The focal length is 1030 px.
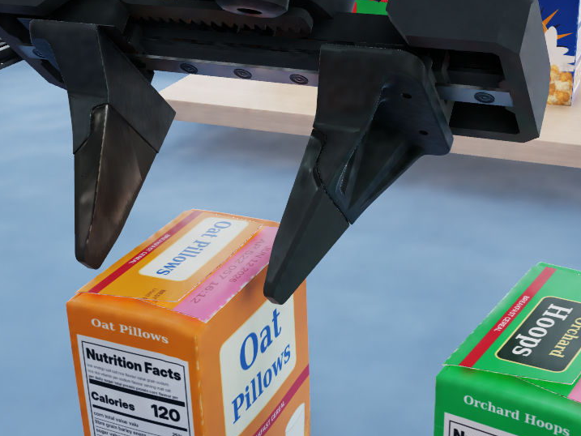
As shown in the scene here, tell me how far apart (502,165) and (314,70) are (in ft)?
1.327

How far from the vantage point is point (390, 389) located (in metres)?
0.463

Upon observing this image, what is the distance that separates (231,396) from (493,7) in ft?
0.444

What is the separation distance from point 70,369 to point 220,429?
0.654ft

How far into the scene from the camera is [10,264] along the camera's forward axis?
1.934 ft

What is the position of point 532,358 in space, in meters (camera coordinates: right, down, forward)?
(0.061, 0.036, 0.260)

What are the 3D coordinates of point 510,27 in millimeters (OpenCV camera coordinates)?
(59, -51, 276)

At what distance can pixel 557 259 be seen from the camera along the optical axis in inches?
22.68

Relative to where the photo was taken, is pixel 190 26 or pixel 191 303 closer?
pixel 191 303

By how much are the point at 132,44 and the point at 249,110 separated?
0.354 metres

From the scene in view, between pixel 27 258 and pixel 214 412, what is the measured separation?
1.066ft

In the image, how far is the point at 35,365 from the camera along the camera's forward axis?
49.0 cm

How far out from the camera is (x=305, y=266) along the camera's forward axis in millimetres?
306

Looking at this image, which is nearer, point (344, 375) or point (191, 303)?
point (191, 303)

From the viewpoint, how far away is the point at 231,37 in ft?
1.101

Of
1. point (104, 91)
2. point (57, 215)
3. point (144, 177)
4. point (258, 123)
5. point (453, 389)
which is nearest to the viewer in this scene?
point (453, 389)

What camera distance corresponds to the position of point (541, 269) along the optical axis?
0.306m

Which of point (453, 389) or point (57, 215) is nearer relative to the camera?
point (453, 389)

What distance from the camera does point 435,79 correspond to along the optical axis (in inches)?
12.00

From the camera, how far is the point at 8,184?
0.702 meters

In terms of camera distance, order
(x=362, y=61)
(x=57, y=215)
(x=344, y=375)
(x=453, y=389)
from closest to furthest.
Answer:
(x=453, y=389) → (x=362, y=61) → (x=344, y=375) → (x=57, y=215)

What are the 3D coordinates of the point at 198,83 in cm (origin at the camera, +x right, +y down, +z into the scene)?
(-6.8, -9.9, 75.4)

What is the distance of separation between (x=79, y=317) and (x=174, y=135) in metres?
0.494
